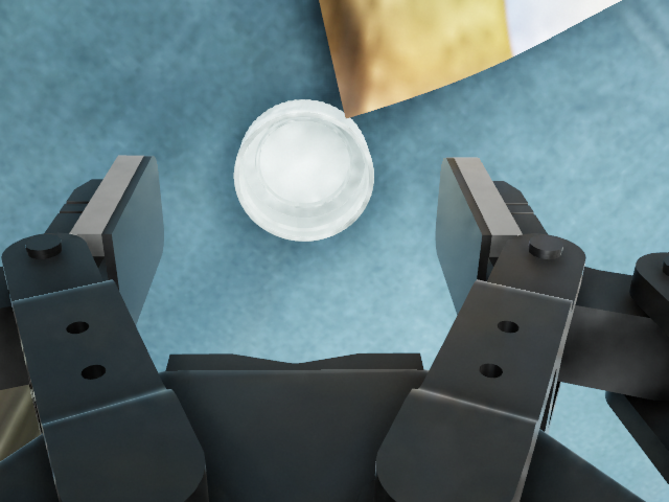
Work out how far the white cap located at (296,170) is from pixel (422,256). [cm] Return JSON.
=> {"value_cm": 4.3}
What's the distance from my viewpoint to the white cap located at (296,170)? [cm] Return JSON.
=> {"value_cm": 19.0}
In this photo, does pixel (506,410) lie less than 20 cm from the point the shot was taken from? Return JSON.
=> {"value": true}
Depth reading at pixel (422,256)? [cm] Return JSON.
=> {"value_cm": 20.5}
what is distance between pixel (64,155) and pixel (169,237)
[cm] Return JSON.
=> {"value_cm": 3.3}
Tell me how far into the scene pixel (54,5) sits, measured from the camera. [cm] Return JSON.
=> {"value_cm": 17.1}
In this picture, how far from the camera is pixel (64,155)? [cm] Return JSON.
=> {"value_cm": 18.8}
